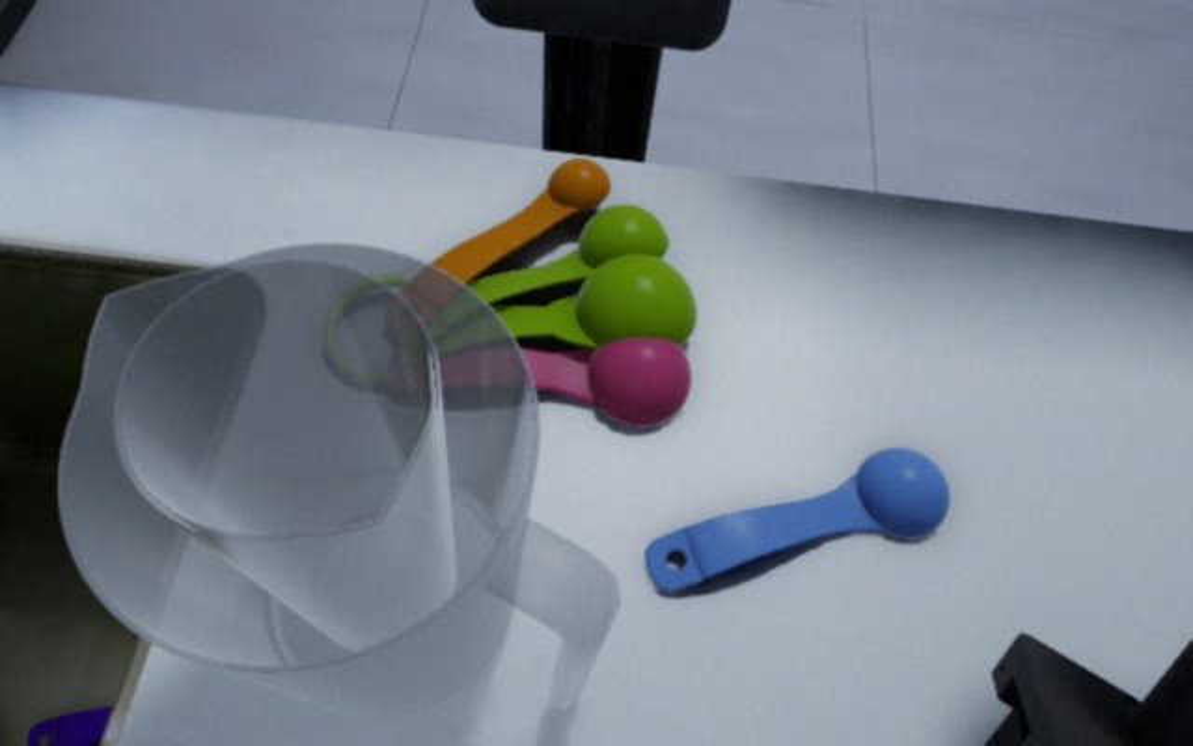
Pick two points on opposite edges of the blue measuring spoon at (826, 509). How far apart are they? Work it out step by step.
Physical size ≈ 10.6 cm
Edge pixels: (647, 548), (948, 483)
Apparent size = √((948 - 647)² + (548 - 483)²) = 308 px
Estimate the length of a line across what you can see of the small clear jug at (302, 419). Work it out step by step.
Physical size ≈ 8.1 cm
Edge pixels: (160, 314), (452, 530)
Apparent size = √((452 - 160)² + (530 - 314)²) = 363 px
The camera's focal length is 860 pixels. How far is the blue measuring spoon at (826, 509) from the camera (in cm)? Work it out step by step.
Distance = focal length · physical size / apparent size = 860 · 10.6 / 308 = 29.6 cm
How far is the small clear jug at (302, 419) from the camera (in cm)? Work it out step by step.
Distance = focal length · physical size / apparent size = 860 · 8.1 / 363 = 19.2 cm
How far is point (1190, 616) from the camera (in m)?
0.291
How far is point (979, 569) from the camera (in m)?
0.295
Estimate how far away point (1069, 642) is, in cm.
28.5
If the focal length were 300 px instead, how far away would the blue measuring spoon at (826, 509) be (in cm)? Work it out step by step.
Distance = focal length · physical size / apparent size = 300 · 10.6 / 308 = 10.3 cm
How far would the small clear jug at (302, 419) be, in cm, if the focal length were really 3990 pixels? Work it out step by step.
Distance = focal length · physical size / apparent size = 3990 · 8.1 / 363 = 89.0 cm
